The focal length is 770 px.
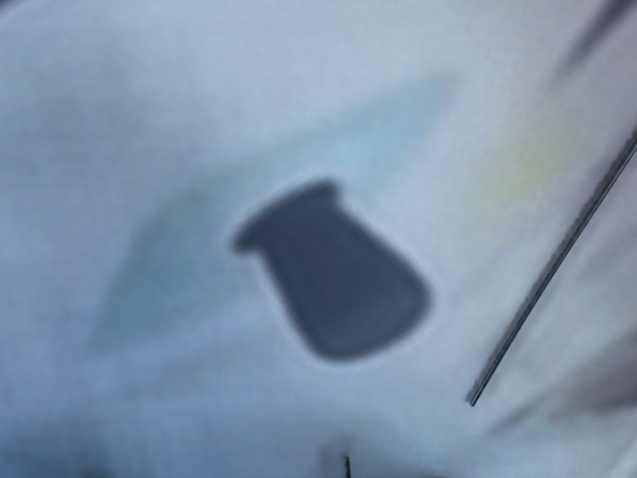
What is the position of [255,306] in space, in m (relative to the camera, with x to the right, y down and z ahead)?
(-0.008, 0.008, 0.097)

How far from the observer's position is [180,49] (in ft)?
0.278

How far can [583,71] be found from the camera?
0.084 metres

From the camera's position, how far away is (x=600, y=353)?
0.325 ft

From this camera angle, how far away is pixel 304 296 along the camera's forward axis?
97 mm

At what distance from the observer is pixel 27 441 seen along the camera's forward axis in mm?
107

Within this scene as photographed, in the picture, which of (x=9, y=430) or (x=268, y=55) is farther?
(x=9, y=430)

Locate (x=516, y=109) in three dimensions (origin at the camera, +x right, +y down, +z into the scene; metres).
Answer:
(0.022, -0.015, 0.086)

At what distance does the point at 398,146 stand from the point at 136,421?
0.052m

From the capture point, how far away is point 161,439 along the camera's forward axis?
4.18 inches

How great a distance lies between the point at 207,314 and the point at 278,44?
1.38 inches

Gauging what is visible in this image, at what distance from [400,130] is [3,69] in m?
0.045

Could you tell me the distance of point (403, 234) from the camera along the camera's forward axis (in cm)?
9.3

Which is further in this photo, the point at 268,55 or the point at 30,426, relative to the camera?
the point at 30,426

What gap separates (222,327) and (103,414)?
0.022 metres

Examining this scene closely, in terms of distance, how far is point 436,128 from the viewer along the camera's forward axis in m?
0.087

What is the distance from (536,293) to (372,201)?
0.023 meters

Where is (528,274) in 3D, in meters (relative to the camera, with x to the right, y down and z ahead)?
(0.026, 0.004, 0.095)

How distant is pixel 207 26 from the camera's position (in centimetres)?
8.3

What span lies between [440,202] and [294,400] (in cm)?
3.4
